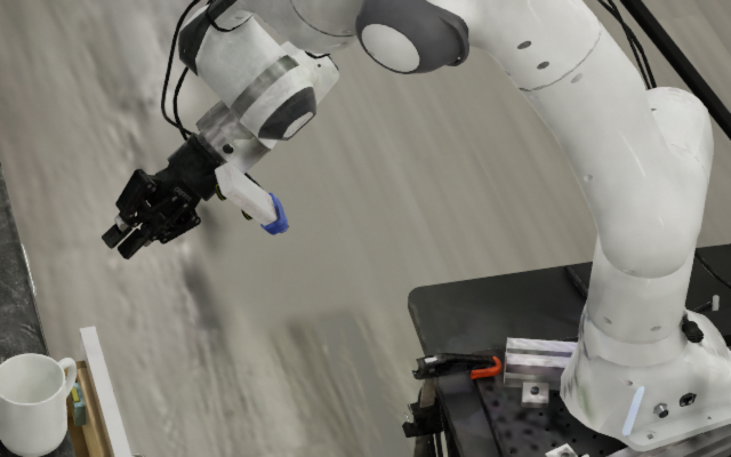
Less than 700 cm from the camera: is that where the spot at (481, 122) is?
(A) Yes
(B) No
Answer: A
Measure the straight-line distance from the spot at (342, 255) to the spot at (578, 123).
(A) 173 cm
(B) 375 cm
Answer: A
How far is the spot at (70, 267) away from the spot at (708, 190)?
(A) 194 cm
(B) 497 cm
(C) 310 cm
(D) 121 cm
Answer: D
How far does the camera sit from the spot at (342, 255)?
(A) 102 cm
(B) 399 cm
(C) 51 cm
(D) 202 cm
Answer: B
how much further back is the spot at (70, 267) compared to the spot at (578, 123)
(A) 44 cm
(B) 85 cm
(C) 164 cm
Answer: C
Give an estimate of the distance between the spot at (594, 306) and the spot at (192, 291).
(A) 264 cm
(B) 152 cm
(C) 50 cm
(D) 87 cm
Answer: B
